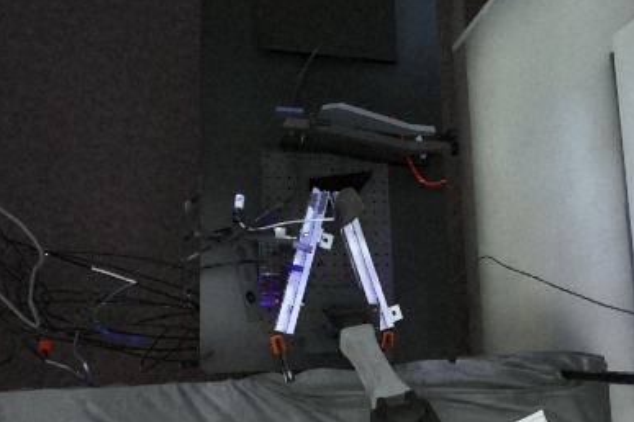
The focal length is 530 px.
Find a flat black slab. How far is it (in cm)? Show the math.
Pixel: (336, 10)
Opposite edges: (259, 1), (396, 14)
Size in the image = sqrt((396 - 259)^2 + (14 - 1)^2) = 138 px
Physical size: about 34.3 cm
Distance = focal length * physical size / size in the image = 530 * 34.3 / 138 = 131.7 cm
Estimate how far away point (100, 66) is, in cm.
189.4
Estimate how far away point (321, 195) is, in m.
1.215
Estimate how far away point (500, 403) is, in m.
1.296
